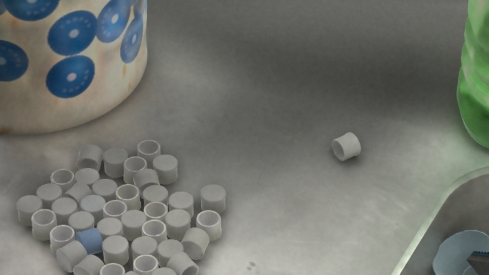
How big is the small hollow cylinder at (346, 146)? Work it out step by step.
Actual size: about 2.5 cm
Opposite edges: (334, 153), (359, 140)
Apparent size = sqrt((359 - 334)^2 + (153 - 140)^2) = 28 px
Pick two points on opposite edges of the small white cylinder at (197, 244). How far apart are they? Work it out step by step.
Actual size: about 2.0 cm
Opposite edges: (184, 237), (205, 249)
Apparent size = sqrt((205 - 184)^2 + (249 - 237)^2) = 24 px
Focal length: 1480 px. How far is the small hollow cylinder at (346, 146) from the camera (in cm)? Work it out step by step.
Depth = focal length * actual size / apparent size = 1480 * 2.5 / 28 = 132.1 cm
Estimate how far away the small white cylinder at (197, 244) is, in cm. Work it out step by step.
Depth = focal length * actual size / apparent size = 1480 * 2.0 / 24 = 123.3 cm
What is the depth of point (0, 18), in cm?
119.1
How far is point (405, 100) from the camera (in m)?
1.318
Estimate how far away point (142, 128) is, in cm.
128.8
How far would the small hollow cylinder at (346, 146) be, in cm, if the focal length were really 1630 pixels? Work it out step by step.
Depth = focal length * actual size / apparent size = 1630 * 2.5 / 28 = 145.5 cm
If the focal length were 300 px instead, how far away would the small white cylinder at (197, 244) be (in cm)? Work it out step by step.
Depth = focal length * actual size / apparent size = 300 * 2.0 / 24 = 25.0 cm
